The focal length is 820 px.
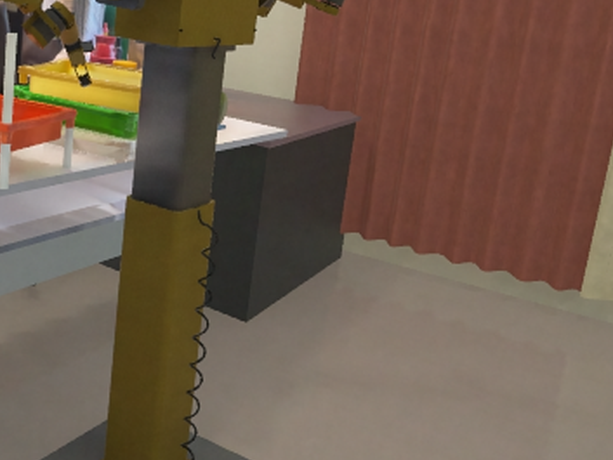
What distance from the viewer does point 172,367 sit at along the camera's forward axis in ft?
6.437

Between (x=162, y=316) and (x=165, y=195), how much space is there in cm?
28.5

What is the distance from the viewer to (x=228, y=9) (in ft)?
5.793

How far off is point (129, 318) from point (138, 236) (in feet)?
0.673

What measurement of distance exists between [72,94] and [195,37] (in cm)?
76.8

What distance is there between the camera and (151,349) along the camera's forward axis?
1.928 m

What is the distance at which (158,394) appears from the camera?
6.404 ft

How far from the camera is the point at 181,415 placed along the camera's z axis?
2.060 metres

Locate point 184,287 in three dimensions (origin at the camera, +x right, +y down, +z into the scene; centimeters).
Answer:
(-28.3, 13.4, 191.8)

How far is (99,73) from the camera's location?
2550 mm

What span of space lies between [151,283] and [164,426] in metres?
0.361

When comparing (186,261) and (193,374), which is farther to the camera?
(193,374)

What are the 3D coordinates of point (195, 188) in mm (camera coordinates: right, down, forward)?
(-253, -94, 1864)

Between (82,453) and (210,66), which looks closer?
(210,66)

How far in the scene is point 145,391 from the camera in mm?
1965

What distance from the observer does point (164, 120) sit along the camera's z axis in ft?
5.870

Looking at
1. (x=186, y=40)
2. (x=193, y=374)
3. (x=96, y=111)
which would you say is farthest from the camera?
(x=96, y=111)

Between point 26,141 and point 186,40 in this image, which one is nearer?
point 186,40

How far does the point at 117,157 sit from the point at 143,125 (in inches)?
18.34

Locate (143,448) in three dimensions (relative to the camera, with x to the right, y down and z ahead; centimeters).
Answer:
(-39.4, 52.5, 200.4)

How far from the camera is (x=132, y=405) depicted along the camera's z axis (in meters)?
1.992

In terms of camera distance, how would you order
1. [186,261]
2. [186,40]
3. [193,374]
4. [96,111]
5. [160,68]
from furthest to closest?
1. [96,111]
2. [193,374]
3. [186,261]
4. [160,68]
5. [186,40]

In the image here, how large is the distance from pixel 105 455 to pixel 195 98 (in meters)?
0.941
